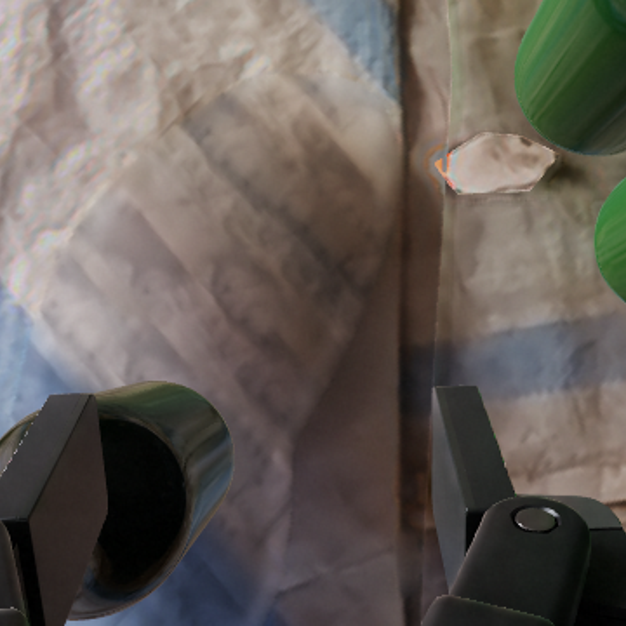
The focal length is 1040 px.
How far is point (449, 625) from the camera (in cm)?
9.2
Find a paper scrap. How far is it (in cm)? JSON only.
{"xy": [505, 169], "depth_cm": 46.7}
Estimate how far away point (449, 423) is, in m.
0.14
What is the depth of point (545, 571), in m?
0.11
